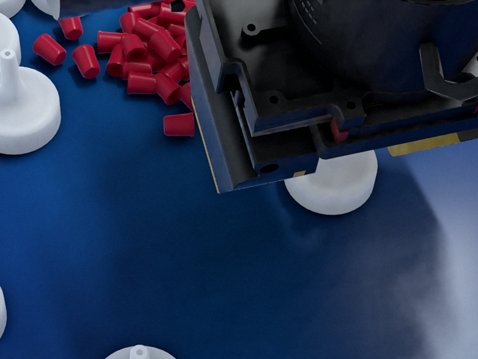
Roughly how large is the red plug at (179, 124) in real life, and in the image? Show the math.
Real span ≈ 1.1 cm
Opposite edges: (163, 125), (194, 124)
Span in pixels = √((194 − 163)² + (125 − 124)²) = 31 px
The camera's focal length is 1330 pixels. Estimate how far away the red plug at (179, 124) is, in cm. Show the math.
Depth = focal length × real span / span in pixels = 1330 × 1.1 / 31 = 47.2 cm
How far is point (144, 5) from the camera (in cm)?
50.6
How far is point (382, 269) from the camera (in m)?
0.45
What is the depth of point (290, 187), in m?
0.47
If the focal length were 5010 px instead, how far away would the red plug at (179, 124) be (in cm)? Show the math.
Depth = focal length × real span / span in pixels = 5010 × 1.1 / 31 = 177.8 cm
